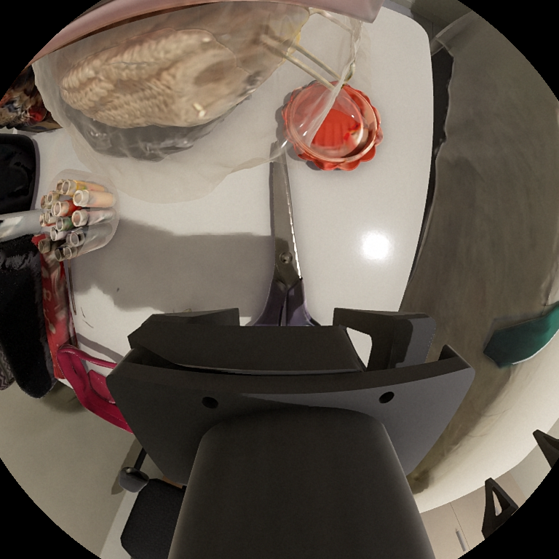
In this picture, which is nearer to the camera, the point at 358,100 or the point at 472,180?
the point at 358,100

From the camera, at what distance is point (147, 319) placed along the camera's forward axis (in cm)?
6.9

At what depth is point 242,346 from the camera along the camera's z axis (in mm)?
62

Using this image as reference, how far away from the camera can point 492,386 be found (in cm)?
25.9

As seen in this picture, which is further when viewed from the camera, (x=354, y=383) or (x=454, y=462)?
(x=454, y=462)

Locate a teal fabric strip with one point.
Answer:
(515,341)

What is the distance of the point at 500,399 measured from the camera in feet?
0.774

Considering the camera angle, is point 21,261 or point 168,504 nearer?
point 21,261

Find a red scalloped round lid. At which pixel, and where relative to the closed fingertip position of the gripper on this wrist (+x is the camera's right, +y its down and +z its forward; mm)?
[330, 148], offset (36, -129, 9)

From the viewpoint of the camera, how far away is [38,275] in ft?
0.507

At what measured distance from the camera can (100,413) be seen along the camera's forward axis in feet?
0.728

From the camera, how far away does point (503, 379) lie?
241 millimetres

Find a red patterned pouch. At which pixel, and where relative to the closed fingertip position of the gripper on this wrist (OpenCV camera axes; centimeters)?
(59, 336), offset (-27.7, 4.6, 3.3)

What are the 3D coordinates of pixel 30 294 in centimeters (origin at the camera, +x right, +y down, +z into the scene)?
(-27.5, 1.6, 14.3)

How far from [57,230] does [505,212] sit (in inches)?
27.79

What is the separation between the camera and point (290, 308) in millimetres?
188

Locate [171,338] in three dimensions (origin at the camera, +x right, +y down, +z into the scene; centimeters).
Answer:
(-3.3, 1.8, 6.3)

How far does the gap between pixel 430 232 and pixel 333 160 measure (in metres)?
0.647

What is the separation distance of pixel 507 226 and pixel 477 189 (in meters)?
0.158

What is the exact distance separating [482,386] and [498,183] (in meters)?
0.449
